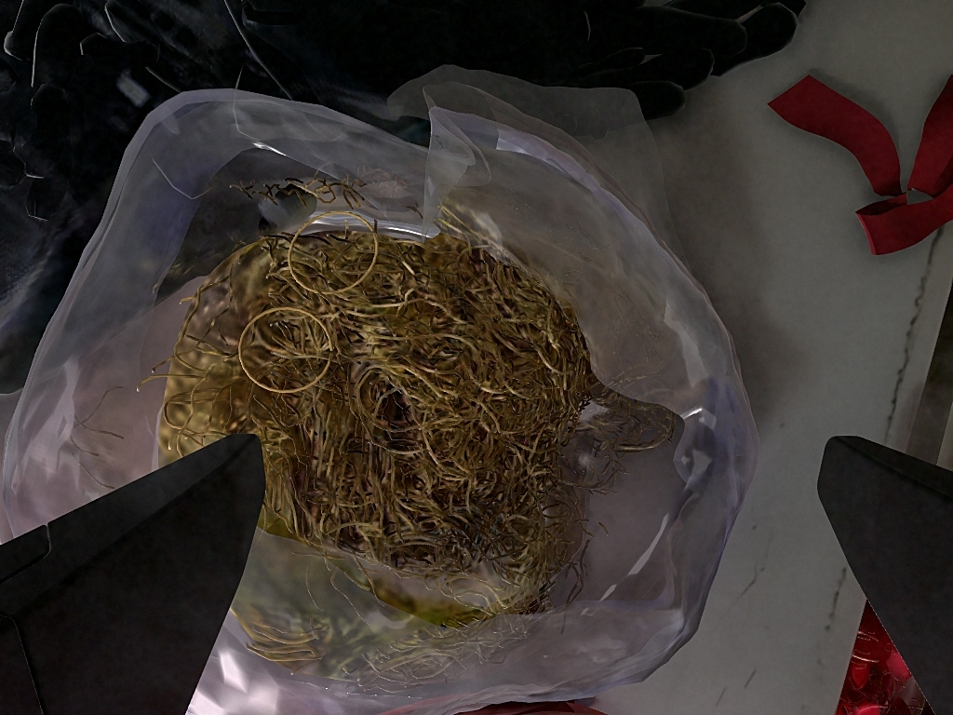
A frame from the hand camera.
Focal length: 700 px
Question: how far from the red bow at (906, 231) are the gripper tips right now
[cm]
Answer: 25.4 centimetres

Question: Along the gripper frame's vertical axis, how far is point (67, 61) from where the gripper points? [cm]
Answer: up by 6.1 centimetres

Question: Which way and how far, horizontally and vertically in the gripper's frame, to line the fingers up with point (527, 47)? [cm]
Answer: right by 1.1 centimetres, then up by 6.7 centimetres

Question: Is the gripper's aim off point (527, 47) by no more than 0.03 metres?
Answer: no

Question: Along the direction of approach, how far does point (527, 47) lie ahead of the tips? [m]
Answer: 0.214 metres

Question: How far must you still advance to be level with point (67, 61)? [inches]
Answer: 7.0 inches

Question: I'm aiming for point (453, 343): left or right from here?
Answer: left

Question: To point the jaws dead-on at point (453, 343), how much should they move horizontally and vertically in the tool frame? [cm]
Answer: left by 1.8 centimetres, then down by 2.8 centimetres

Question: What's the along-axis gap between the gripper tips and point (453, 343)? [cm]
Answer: 12.8 centimetres

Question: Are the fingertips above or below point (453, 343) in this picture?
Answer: below

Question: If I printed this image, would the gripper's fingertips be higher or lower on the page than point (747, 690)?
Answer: higher

